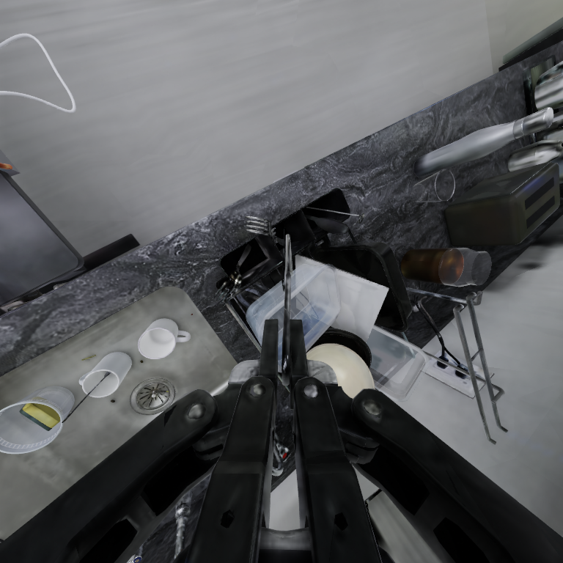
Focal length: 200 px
the dish rack located at x=476, y=327 lateral offset from the jaws: 9.5in right
fingers to the dish rack located at x=476, y=327 forward along the gripper's pointing direction: 4.3in
